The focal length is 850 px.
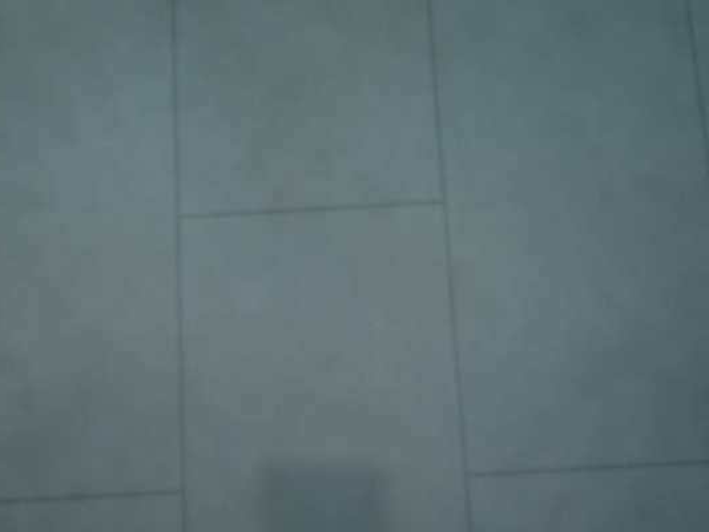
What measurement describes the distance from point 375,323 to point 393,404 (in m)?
0.09

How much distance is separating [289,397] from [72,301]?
0.27 m

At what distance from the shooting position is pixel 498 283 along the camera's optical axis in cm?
95.8

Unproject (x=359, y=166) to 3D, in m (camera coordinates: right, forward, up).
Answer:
(0.006, 0.984, 0.114)

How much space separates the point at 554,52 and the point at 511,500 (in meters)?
0.52

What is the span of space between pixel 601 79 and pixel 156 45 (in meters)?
0.53

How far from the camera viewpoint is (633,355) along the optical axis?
942 millimetres

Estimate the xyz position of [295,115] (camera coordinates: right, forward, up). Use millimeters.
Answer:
(-68, 995, 176)

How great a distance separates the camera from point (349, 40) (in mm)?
1011

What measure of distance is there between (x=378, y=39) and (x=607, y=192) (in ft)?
1.05

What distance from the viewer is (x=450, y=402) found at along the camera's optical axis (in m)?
0.94

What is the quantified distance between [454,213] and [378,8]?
265 millimetres

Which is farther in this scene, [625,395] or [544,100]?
[544,100]

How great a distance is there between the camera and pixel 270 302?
0.96 metres

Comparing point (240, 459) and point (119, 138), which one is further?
point (119, 138)

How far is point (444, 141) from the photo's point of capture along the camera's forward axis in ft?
3.24

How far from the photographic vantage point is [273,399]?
0.94 metres

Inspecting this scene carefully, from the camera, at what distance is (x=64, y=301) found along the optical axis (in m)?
0.96

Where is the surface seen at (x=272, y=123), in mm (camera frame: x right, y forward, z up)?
(-96, 994, 167)

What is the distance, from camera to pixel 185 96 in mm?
1001

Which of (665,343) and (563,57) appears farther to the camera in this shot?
(563,57)
